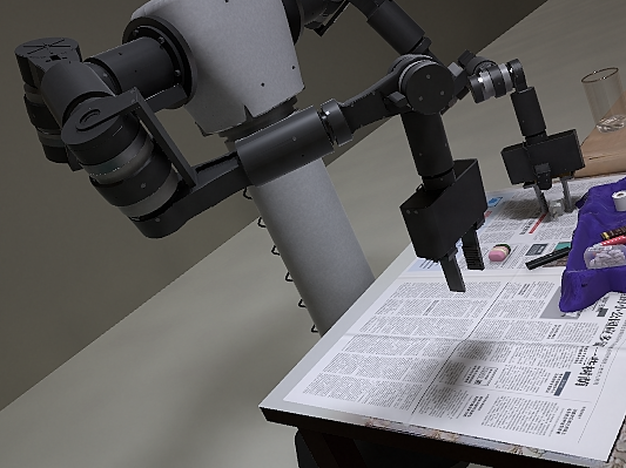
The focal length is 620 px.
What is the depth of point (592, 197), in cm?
122.6
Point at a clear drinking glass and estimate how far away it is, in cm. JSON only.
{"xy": [616, 119], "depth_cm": 143.6}
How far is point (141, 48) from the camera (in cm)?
109.2
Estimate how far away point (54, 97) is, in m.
0.805
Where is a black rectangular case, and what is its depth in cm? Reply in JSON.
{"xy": [542, 263], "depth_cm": 113.9}
